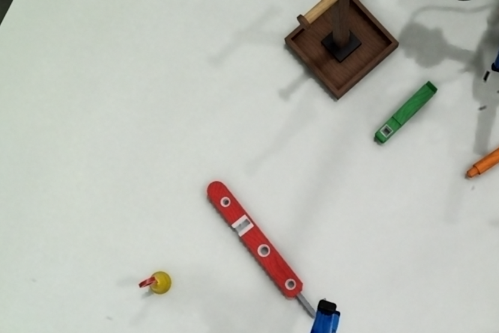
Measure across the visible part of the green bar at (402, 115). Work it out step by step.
Real span ≈ 9.5 cm
Opposite edges: (377, 140), (434, 85)
Span in the image = √((434 − 377)² + (140 − 85)²) = 79 px
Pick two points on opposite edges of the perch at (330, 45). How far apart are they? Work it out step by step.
Real span ≈ 10.2 cm
Opposite edges: (308, 67), (369, 11)
Span in the image = √((369 − 308)² + (67 − 11)²) = 83 px
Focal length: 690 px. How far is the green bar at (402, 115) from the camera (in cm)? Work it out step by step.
Distance = focal length × real span / span in the image = 690 × 9.5 / 79 = 83.0 cm
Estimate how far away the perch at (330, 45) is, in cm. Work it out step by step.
Distance = focal length × real span / span in the image = 690 × 10.2 / 83 = 84.8 cm
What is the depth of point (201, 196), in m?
0.86
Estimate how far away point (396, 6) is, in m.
0.86
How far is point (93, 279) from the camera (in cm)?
86.0
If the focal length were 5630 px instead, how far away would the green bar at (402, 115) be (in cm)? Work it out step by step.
Distance = focal length × real span / span in the image = 5630 × 9.5 / 79 = 677.0 cm
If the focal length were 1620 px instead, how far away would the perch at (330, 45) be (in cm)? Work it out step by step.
Distance = focal length × real span / span in the image = 1620 × 10.2 / 83 = 199.1 cm
